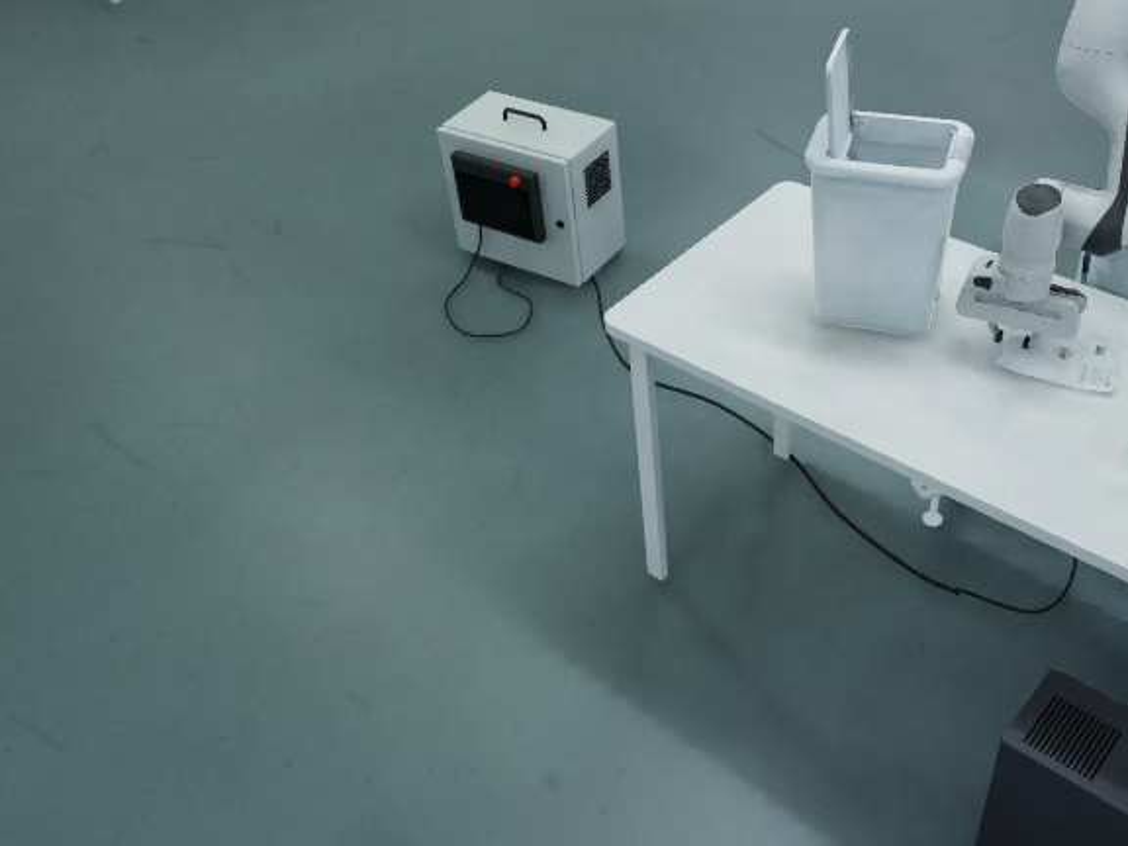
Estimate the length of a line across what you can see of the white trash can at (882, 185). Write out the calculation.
Physical size: about 23.9 cm
Edge pixels: (811, 170), (955, 202)
Apparent size = sqrt((955 - 811)^2 + (202 - 170)^2) = 148 px
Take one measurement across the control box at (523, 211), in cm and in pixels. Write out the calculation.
Physical size: about 52.1 cm
Edge pixels: (453, 215), (622, 207)
Apparent size = sqrt((622 - 453)^2 + (215 - 207)^2) = 169 px
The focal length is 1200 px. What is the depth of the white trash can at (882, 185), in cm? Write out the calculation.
Depth = focal length * physical size / apparent size = 1200 * 23.9 / 148 = 193.8 cm
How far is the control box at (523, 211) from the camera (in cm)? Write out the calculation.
Depth = focal length * physical size / apparent size = 1200 * 52.1 / 169 = 369.9 cm
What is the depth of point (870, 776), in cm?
233.3
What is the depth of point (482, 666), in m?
2.598
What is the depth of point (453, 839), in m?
2.303
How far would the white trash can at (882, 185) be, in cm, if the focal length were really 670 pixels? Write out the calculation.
Depth = focal length * physical size / apparent size = 670 * 23.9 / 148 = 108.2 cm
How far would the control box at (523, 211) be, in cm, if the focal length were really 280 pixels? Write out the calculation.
Depth = focal length * physical size / apparent size = 280 * 52.1 / 169 = 86.3 cm
